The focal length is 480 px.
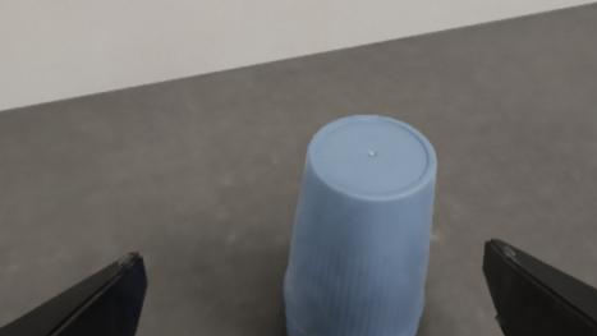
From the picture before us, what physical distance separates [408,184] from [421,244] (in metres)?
0.038

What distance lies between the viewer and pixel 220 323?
31.5cm

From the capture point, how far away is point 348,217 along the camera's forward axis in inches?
7.92

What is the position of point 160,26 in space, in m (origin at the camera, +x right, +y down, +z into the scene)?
(-0.138, -0.141, 0.493)

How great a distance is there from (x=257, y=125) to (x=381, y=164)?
0.272 meters

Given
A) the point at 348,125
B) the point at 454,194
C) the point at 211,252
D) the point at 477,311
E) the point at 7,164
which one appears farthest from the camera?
the point at 7,164

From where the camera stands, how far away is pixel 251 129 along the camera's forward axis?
18.22 inches

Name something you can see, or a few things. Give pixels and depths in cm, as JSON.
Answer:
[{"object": "blue cup", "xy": [343, 286], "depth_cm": 22.6}]

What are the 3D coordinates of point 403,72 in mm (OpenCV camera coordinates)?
(115, -104, 531)

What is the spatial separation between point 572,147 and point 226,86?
34.1 centimetres

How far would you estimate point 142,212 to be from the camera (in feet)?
1.273

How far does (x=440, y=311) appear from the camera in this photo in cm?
31.9

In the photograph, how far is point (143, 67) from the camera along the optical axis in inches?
20.27

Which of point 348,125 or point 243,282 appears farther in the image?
point 243,282

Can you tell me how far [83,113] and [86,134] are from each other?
35 millimetres

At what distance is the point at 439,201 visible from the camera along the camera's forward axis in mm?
392

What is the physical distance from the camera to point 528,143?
0.443m

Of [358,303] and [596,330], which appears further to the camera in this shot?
[358,303]
